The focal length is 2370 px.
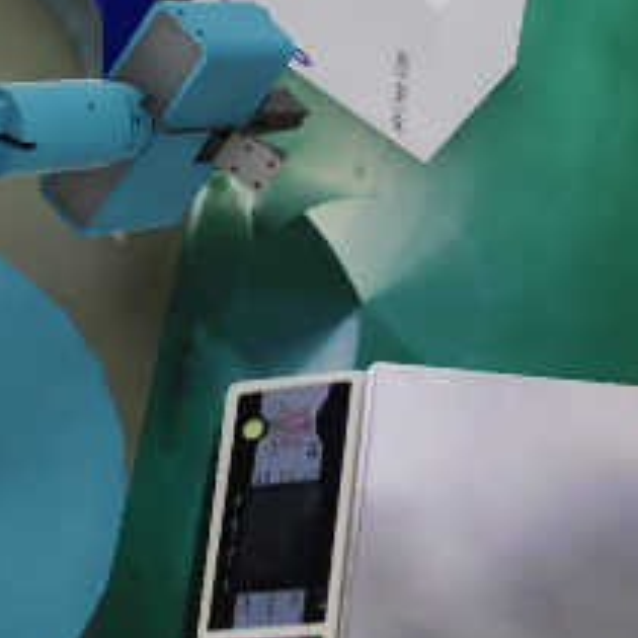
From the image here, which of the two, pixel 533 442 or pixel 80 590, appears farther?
pixel 80 590

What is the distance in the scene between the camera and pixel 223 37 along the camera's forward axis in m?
1.289

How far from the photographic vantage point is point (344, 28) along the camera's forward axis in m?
1.672

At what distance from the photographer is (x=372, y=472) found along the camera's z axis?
1.529 metres

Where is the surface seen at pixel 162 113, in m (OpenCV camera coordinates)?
(-0.085, -0.112, 1.293)

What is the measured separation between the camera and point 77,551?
2125 millimetres

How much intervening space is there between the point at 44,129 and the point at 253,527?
43.2cm

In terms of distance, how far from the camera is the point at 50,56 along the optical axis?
104.42 inches

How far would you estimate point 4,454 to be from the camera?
2.162 metres

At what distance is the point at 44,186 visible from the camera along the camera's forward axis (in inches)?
53.01

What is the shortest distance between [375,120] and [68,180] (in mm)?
460

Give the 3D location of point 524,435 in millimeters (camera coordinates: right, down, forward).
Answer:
(133, 76, 1539)

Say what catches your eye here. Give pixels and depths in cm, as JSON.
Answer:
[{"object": "weighing scale", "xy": [490, 487], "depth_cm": 152.4}, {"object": "digital scale", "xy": [290, 490], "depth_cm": 156.7}]

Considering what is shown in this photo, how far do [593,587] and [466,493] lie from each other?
0.331 ft

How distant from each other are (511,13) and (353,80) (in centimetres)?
12.6

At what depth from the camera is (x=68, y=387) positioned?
7.183 ft
